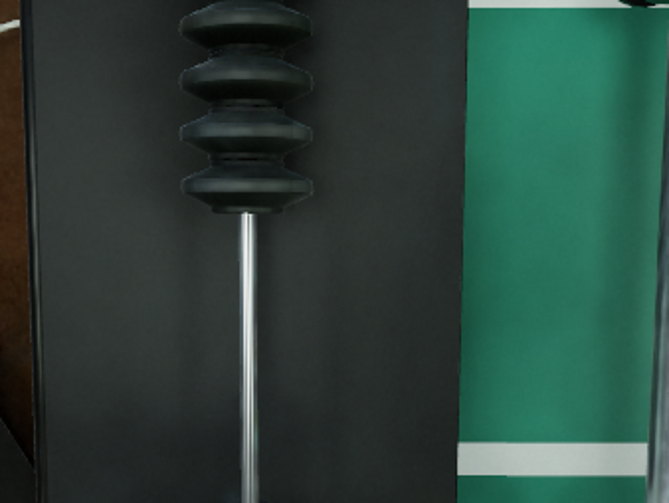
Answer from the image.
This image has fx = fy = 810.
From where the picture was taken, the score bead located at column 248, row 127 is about 179 mm away.
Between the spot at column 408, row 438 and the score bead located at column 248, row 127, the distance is 97 mm.
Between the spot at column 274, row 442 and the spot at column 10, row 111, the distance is 950 mm.
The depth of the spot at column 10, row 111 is 1045 mm.
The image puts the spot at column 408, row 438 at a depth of 220 mm.
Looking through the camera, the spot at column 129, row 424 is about 215 mm away.
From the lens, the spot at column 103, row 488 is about 216 mm away.
